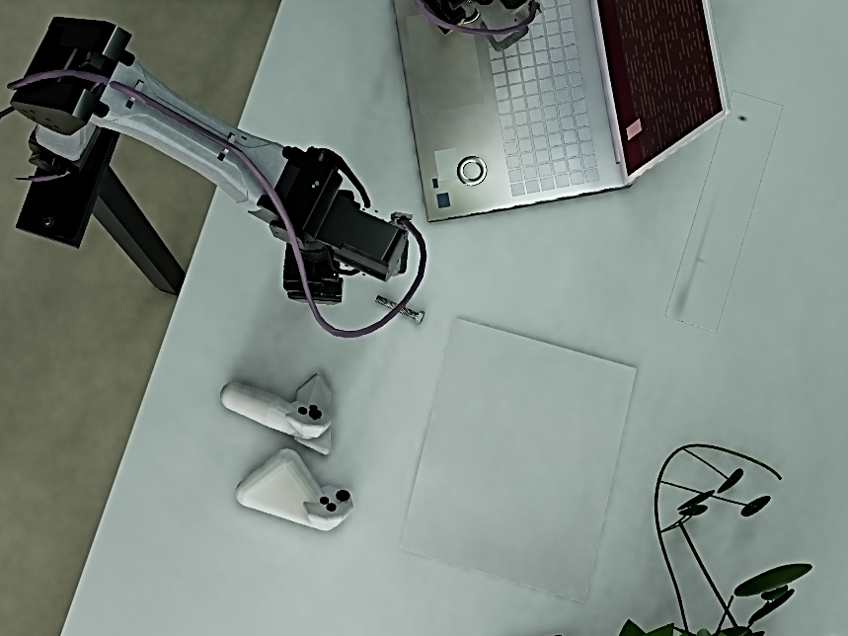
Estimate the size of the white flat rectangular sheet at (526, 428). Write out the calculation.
Real span ~ 28.6 cm
Edges: (491, 575), (547, 343)
Span in the image = sqrt((547 - 491)**2 + (575 - 343)**2) = 239 px
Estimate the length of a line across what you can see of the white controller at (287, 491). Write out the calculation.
Real span ~ 11.4 cm
Edges: (256, 468), (333, 527)
Span in the image = sqrt((333 - 256)**2 + (527 - 468)**2) = 97 px
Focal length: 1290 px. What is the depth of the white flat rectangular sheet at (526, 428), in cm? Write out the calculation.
Distance = focal length * real span / span in the image = 1290 * 28.6 / 239 = 154.4 cm
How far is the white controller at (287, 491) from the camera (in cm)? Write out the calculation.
Distance = focal length * real span / span in the image = 1290 * 11.4 / 97 = 151.6 cm
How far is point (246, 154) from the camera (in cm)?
119.6
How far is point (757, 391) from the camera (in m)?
1.552
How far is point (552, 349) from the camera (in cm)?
155.9
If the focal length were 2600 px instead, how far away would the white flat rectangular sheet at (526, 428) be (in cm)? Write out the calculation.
Distance = focal length * real span / span in the image = 2600 * 28.6 / 239 = 311.1 cm
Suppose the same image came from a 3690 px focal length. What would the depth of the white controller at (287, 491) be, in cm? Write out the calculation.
Distance = focal length * real span / span in the image = 3690 * 11.4 / 97 = 433.7 cm
